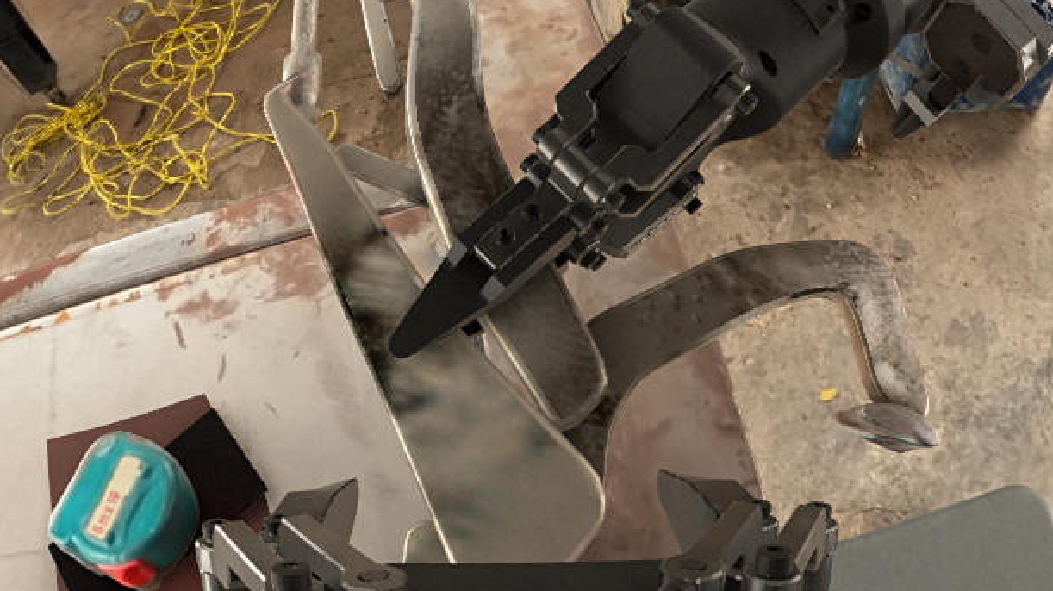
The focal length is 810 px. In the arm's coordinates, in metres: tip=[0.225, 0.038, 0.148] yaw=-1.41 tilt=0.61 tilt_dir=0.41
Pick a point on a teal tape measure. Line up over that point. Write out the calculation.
Teal tape measure: pixel (114, 522)
Spot straight below the gripper: (538, 540)
Offset right in the image ≈ -0.172 m
Offset up in the image ≈ 0.004 m
Image right, in the arm's axes = (cos(yaw), sin(yaw)) = (cos(-1.41), sin(-1.41)) = (0.160, -0.987)
Image up, in the arm's axes = (-sin(yaw), cos(yaw)) = (0.987, 0.160)
Move = offset right × image right + offset up × image up = -0.172 × (0.160, -0.987) + 0.004 × (0.987, 0.160) = (-0.024, 0.170) m
Target = tip + move = (0.225, 0.038) + (-0.024, 0.170) = (0.201, 0.208) m
Distance to move = √((-0.024)² + 0.170²) = 0.172 m
Lined up to begin with (within 0.02 m)? 0.172 ≥ 0.02, so no
